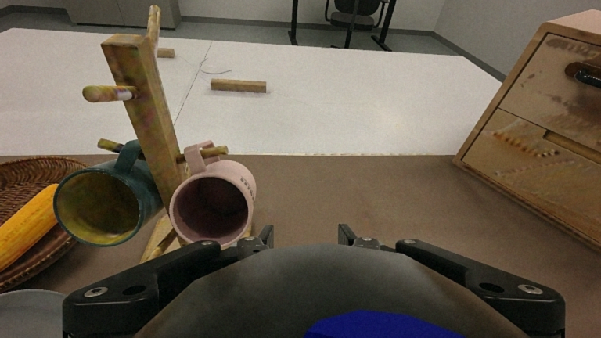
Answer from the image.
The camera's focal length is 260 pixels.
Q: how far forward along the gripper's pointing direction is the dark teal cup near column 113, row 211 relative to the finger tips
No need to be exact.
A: approx. 14 centimetres
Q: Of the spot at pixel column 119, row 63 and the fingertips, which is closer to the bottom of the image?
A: the fingertips
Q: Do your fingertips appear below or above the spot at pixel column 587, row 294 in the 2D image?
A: above
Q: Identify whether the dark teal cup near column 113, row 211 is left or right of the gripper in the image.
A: left
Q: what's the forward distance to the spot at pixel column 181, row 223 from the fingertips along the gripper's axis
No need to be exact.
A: approx. 10 centimetres
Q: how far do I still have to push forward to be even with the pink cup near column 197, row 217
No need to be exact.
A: approx. 14 centimetres
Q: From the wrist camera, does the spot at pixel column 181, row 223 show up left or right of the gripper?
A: left
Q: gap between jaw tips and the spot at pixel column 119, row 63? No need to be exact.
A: approx. 18 centimetres
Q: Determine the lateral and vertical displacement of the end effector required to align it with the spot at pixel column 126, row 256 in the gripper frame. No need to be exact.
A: left by 28 centimetres / down by 10 centimetres
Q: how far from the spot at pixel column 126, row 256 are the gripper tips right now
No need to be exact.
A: approx. 39 centimetres
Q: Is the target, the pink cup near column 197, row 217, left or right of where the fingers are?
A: left
